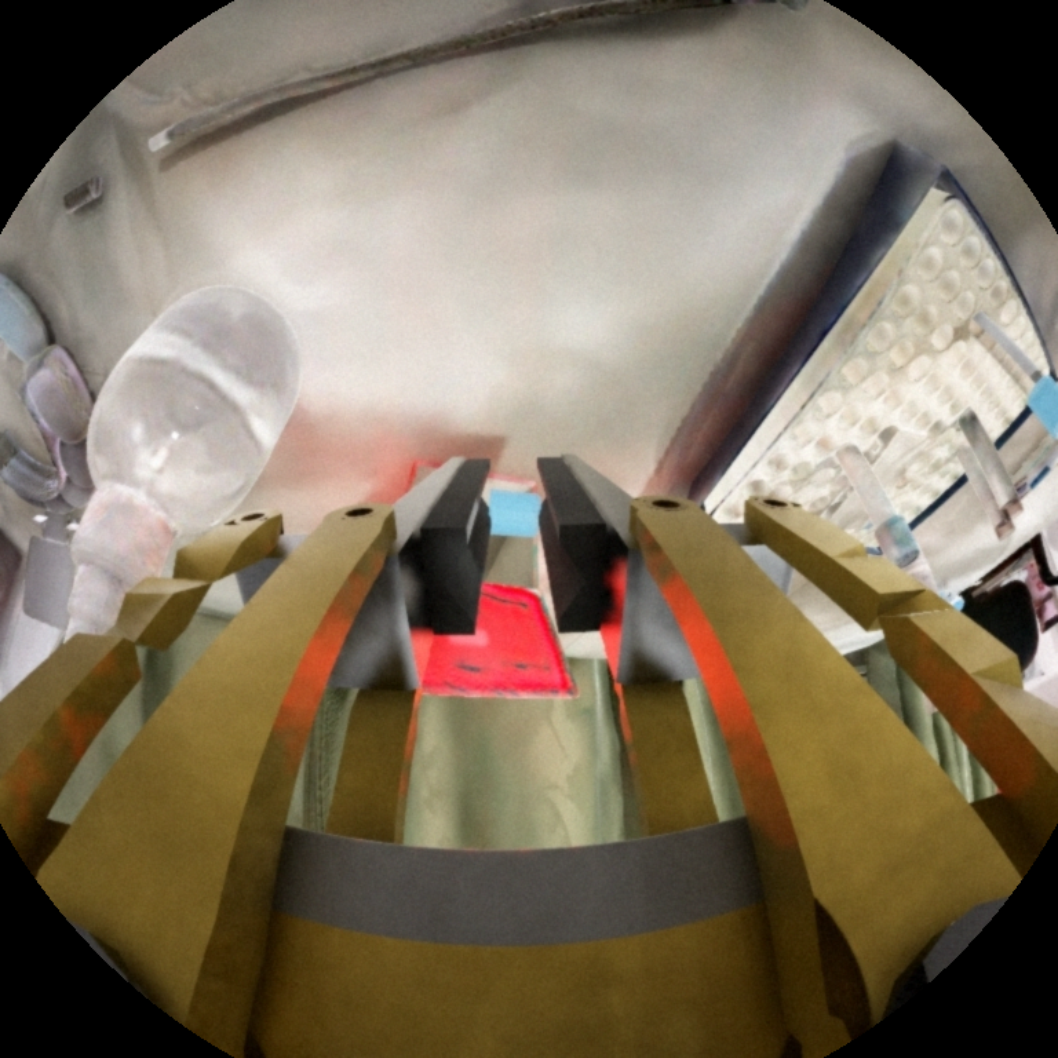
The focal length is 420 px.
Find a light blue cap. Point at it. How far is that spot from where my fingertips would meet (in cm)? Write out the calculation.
Where the fingertips would meet: at (514, 490), depth ≈ 13.0 cm
Light blue cap: at (507, 521), depth ≈ 12.8 cm
Ahead = object depth - fingertip depth = 12.8 - 13.0 = -0.2 cm
Right of the fingertips ≈ -0.2 cm
Down from the fingertips ≈ 1.0 cm
Distance = √(ahead² + right² + down²) = √((-0.2)² + (-0.2)² + 1.0²) = 1.0 cm
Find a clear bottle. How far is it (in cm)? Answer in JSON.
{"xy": [181, 437], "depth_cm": 7.3}
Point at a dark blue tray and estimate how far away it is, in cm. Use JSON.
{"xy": [832, 298], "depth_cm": 9.0}
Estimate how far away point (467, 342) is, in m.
0.12
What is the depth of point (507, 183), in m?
0.08
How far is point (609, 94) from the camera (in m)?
0.06
